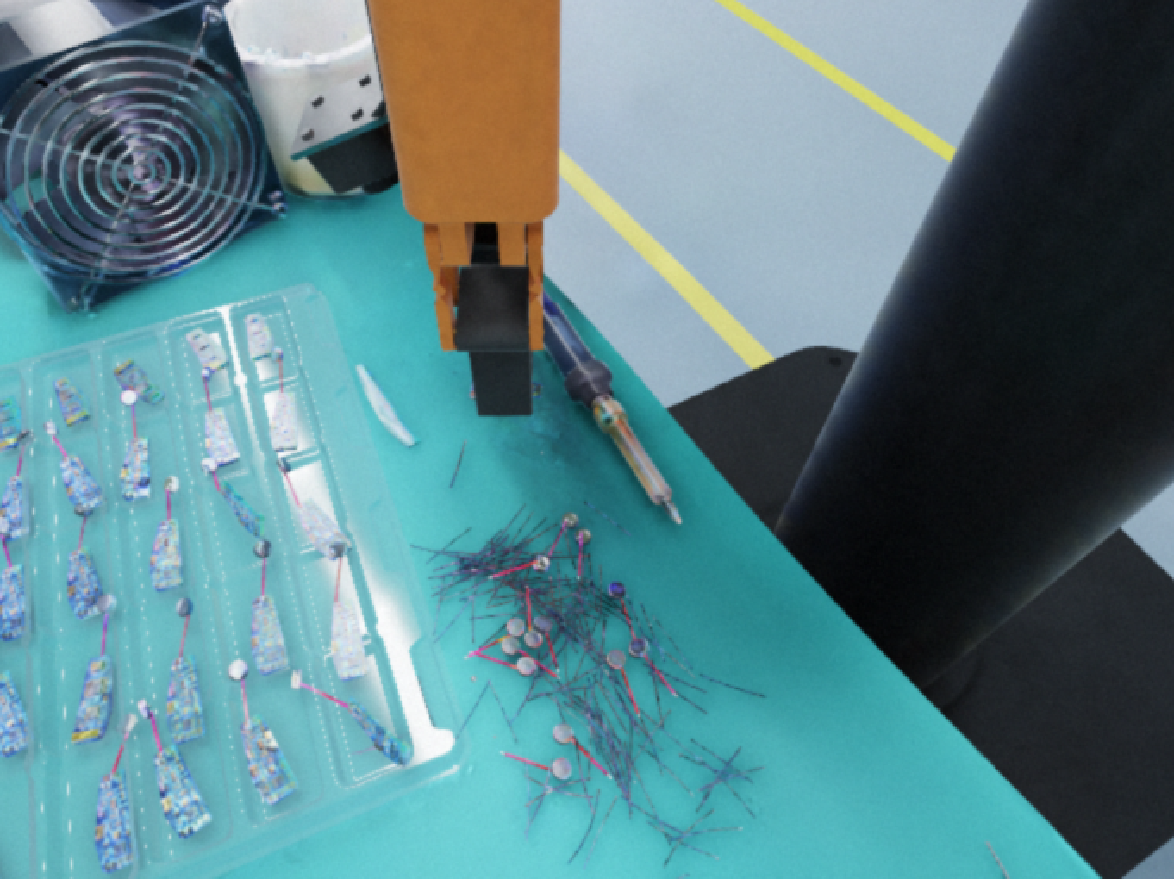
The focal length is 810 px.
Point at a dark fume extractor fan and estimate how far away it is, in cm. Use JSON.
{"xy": [193, 142], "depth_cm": 38.0}
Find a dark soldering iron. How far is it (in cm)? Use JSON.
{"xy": [562, 347], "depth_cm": 35.2}
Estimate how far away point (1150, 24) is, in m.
0.233
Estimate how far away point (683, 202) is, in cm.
156.5
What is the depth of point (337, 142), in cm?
21.9
